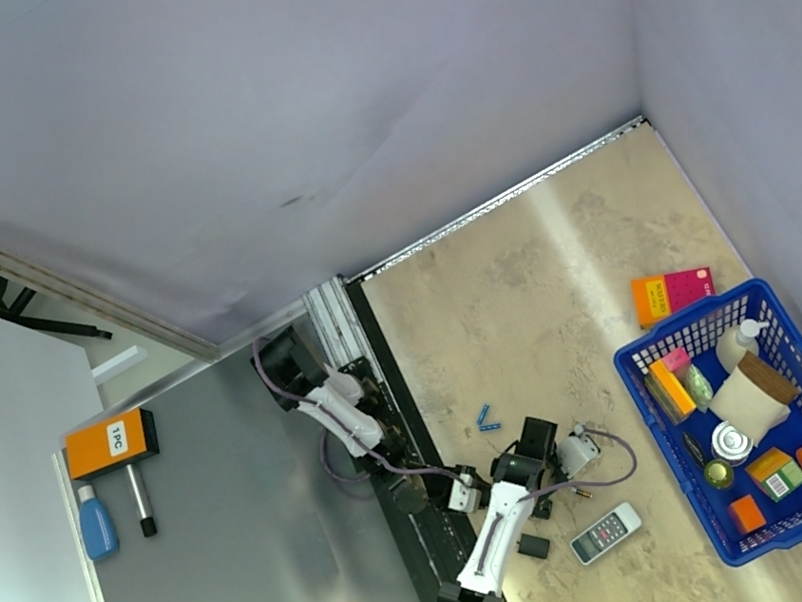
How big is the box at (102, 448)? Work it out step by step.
Actual size ≈ 19.1 cm
Edges: (68, 461), (155, 428)
Size in the image = √((155 - 68)² + (461 - 428)²) = 93 px
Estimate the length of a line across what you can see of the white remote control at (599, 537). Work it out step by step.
Actual size ≈ 13.4 cm
Edges: (576, 555), (635, 511)
Size in the image = √((635 - 576)² + (555 - 511)²) = 74 px
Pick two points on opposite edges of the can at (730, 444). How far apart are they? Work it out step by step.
Actual size ≈ 6.6 cm
Edges: (712, 435), (748, 453)
Size in the image = √((748 - 712)² + (453 - 435)²) = 40 px
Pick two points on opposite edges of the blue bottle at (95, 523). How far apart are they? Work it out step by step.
Actual size ≈ 15.8 cm
Edges: (86, 486), (104, 557)
Size in the image = √((104 - 86)² + (557 - 486)²) = 73 px
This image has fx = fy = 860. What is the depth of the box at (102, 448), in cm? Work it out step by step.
Distance = focal length · actual size / size in the image = 860 · 19.1 / 93 = 176.6 cm
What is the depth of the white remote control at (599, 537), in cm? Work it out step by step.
Distance = focal length · actual size / size in the image = 860 · 13.4 / 74 = 155.7 cm
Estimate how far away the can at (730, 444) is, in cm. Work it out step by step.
Distance = focal length · actual size / size in the image = 860 · 6.6 / 40 = 141.9 cm
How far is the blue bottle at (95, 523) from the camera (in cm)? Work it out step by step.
Distance = focal length · actual size / size in the image = 860 · 15.8 / 73 = 186.1 cm
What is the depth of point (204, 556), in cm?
174.7
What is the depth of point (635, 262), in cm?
171.9
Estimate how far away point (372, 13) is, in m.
1.237
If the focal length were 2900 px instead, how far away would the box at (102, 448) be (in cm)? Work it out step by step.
Distance = focal length · actual size / size in the image = 2900 · 19.1 / 93 = 595.6 cm
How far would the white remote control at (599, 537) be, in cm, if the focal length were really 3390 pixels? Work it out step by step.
Distance = focal length · actual size / size in the image = 3390 · 13.4 / 74 = 613.9 cm
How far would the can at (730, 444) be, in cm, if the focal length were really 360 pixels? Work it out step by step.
Distance = focal length · actual size / size in the image = 360 · 6.6 / 40 = 59.4 cm
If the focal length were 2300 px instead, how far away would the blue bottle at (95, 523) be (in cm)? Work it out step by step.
Distance = focal length · actual size / size in the image = 2300 · 15.8 / 73 = 497.8 cm
